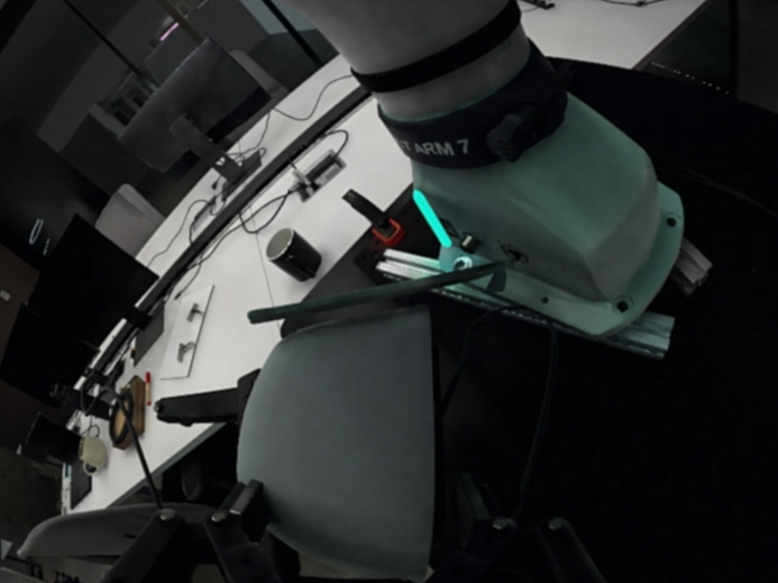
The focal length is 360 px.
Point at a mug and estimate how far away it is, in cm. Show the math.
Location: (281, 244)
Edges: (283, 270), (307, 240)
Size in pixels = √((307 − 283)² + (270 − 240)²) = 38 px
Real size ≈ 8.2 cm
Distance from the camera = focal length × real size / size in pixels = 360 × 8.2 / 38 = 77.7 cm
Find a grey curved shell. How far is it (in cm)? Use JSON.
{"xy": [328, 402], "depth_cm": 15.5}
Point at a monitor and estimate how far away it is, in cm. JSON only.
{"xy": [167, 134], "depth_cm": 117.3}
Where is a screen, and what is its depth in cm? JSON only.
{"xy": [42, 365], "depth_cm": 88.3}
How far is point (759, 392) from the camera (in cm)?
13.4
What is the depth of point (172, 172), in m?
1.336
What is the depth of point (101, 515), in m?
0.474
